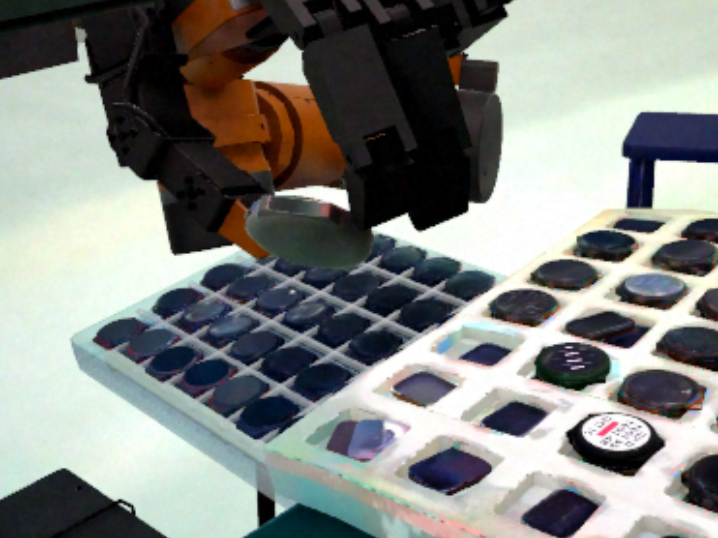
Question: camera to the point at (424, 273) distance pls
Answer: 122.6 cm.

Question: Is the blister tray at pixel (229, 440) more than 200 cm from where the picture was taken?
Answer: No.

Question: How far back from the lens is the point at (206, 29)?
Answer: 49.0 cm.

